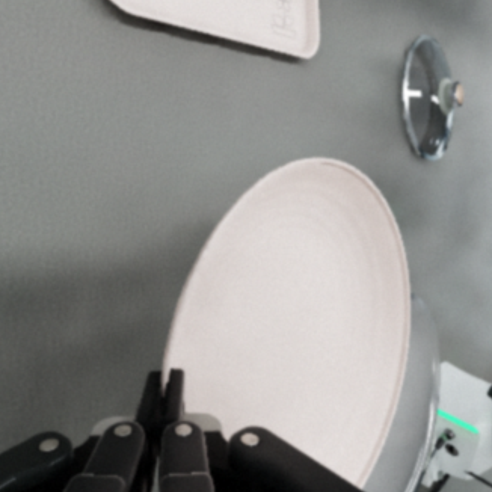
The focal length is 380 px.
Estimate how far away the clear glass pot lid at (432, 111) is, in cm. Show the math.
True size ~ 24.3 cm
Endpoints: (432, 38), (432, 161)
Size in pixels = 161 - 38 = 123 px
Depth = focal length * true size / size in pixels = 380 * 24.3 / 123 = 75.1 cm
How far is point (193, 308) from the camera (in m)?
0.173
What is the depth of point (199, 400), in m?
0.180
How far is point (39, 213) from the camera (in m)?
0.299
